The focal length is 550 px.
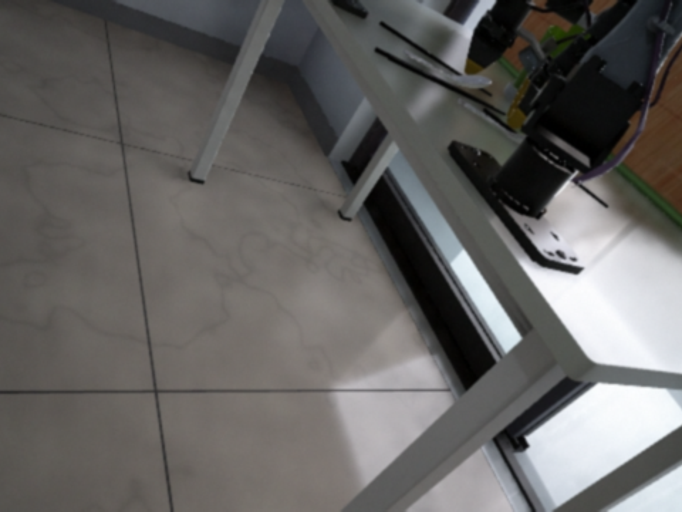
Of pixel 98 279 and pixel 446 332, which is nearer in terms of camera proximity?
pixel 98 279

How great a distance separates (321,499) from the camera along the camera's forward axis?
104.3 centimetres

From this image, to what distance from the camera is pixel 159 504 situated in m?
0.881

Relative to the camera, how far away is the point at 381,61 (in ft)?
2.644

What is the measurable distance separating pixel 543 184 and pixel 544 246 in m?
0.064

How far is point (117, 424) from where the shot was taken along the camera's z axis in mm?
938

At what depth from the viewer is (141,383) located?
1019 millimetres

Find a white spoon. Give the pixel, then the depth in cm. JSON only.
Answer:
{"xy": [472, 83], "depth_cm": 92.3}

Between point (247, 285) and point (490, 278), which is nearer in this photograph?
point (490, 278)

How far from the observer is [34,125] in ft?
4.534

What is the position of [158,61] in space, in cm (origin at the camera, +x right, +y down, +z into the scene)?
(-66.8, -70.9, 198.3)

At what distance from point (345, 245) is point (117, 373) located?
88.7cm

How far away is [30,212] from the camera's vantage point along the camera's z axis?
1172 mm

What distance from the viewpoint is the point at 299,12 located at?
2252 mm

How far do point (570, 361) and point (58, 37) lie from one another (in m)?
1.880

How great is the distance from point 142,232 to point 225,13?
4.046 ft

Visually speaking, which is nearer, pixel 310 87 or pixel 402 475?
pixel 402 475

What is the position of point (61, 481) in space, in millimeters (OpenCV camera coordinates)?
(-430, 347, 828)
